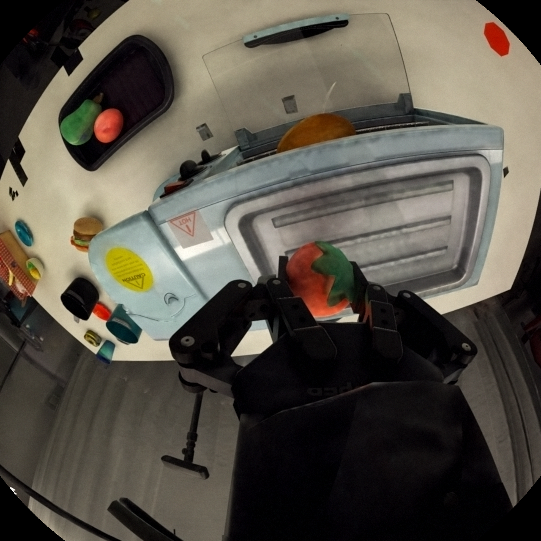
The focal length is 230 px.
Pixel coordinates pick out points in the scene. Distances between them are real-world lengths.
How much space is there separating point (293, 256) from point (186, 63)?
0.333m

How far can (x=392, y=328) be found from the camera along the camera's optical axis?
0.283 feet

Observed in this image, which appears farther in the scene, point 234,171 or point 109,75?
point 109,75

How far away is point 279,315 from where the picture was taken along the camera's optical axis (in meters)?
0.103

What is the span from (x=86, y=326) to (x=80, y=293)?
1.271 feet

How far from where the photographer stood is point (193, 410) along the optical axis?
625 mm

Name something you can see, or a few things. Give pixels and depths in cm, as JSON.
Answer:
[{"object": "red toy", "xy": [112, 123], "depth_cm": 25.2}, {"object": "green pear", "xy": [72, 129], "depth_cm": 23.0}, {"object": "toy strawberry", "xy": [332, 289], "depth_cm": 12.7}, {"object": "blue cup", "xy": [106, 350], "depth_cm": 76.3}]

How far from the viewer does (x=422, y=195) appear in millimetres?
155

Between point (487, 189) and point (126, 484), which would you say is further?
point (126, 484)

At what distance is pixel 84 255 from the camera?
49.0cm

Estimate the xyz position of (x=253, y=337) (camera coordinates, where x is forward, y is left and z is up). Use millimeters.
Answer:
(657, 50, -195)

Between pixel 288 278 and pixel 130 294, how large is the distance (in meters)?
0.209

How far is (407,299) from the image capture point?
11.5cm

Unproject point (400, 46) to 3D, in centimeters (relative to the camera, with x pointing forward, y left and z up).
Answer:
(18.5, -18.6, 32.0)

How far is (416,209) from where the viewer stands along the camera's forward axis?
0.541ft

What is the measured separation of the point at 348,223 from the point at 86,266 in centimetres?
67.1

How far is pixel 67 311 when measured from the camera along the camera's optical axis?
70.4 cm

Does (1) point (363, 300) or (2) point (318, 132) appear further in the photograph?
(2) point (318, 132)
